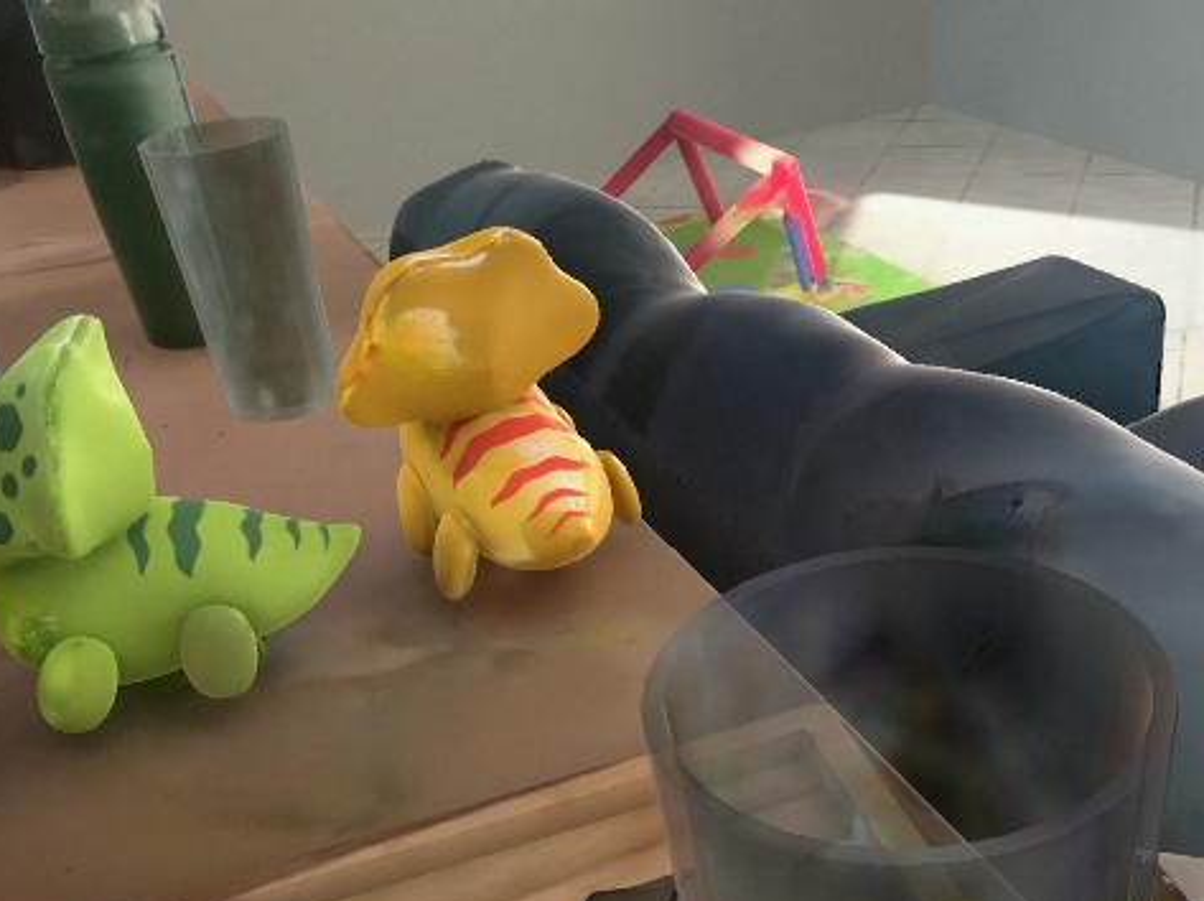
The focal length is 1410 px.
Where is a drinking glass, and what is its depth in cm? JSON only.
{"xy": [958, 716], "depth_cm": 22.5}
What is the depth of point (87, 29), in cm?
73.0
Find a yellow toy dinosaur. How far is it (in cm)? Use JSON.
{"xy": [472, 454], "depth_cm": 53.8}
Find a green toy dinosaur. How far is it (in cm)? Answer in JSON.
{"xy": [90, 589], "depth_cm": 48.0}
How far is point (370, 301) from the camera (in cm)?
50.7
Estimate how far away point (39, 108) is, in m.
1.223
